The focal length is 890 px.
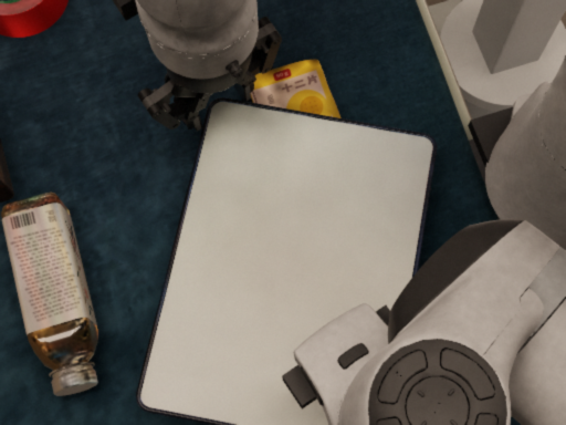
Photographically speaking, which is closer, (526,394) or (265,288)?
(526,394)

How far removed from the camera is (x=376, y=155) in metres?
0.85

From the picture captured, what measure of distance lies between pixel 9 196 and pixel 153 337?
212 millimetres

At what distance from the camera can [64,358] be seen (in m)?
0.79

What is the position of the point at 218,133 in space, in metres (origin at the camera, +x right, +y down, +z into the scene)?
(-0.063, -0.076, 0.863)

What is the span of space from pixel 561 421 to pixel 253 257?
385mm

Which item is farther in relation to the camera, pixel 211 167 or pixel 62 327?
pixel 211 167

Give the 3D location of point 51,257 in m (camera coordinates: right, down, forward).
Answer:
(-0.210, 0.041, 0.810)

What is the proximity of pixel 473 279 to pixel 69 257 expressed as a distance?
437 millimetres

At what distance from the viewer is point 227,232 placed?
831 millimetres

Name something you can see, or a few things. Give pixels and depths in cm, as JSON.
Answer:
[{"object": "bottle", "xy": [38, 290], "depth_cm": 80.0}]

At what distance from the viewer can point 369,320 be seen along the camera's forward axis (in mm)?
610

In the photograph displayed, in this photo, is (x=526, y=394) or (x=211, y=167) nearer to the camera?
(x=526, y=394)

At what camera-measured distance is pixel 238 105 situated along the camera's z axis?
2.859 ft

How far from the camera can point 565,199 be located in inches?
30.40

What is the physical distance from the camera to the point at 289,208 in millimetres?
837

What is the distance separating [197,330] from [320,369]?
0.23 meters

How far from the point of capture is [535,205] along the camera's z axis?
809 millimetres
